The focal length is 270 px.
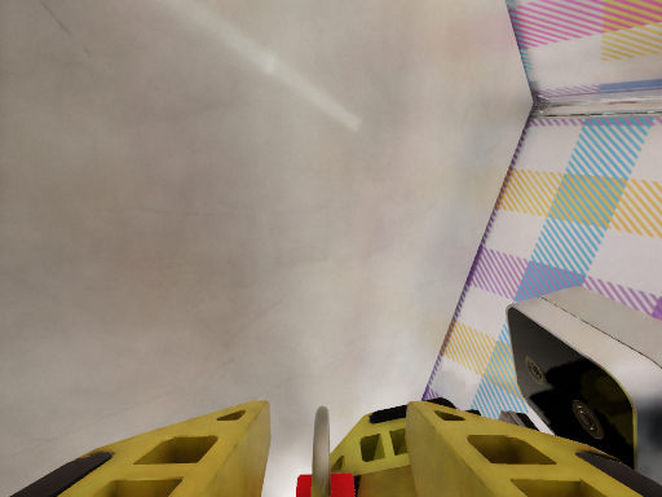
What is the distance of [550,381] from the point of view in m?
0.08

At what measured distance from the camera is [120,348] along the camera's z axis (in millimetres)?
151

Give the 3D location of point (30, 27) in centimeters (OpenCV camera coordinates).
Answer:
(-10.9, -8.0, 9.8)

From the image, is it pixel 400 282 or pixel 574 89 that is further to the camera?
pixel 574 89

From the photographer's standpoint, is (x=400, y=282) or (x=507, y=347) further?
(x=507, y=347)

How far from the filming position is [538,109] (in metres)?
0.53

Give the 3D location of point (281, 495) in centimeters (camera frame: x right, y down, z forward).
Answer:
(-5.7, 28.0, 31.0)

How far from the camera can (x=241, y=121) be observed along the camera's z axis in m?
0.16

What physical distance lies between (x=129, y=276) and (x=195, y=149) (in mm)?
75

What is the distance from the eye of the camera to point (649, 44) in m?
0.36

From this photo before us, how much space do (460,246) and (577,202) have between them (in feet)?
0.82

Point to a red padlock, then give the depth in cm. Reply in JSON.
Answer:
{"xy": [321, 445], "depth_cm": 6.5}

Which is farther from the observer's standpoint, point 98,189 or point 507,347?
point 507,347

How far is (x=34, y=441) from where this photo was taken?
0.14m

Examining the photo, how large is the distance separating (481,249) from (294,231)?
534 mm

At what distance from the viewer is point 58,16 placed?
102mm

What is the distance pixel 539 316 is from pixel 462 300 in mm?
595

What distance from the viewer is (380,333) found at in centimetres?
35.8
